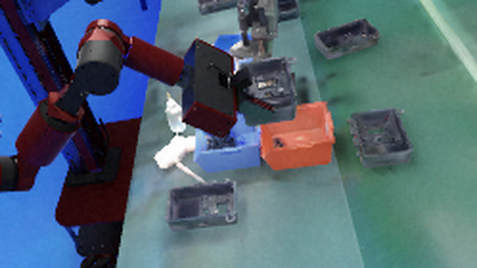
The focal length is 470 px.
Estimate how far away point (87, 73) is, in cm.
62.8
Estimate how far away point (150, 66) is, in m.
0.703
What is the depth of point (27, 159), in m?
0.784
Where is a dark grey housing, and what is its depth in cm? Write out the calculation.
Location: (340, 35)
Endpoints: (317, 47), (377, 29)
Size in the image = √((377 − 317)² + (47 − 29)²) = 63 px
Actual size ≈ 15.2 cm
Distance from the camera = focal length × actual size ÷ size in the image = 470 × 15.2 ÷ 63 = 113.4 cm
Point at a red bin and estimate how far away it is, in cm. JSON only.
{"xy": [311, 148], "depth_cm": 91.7}
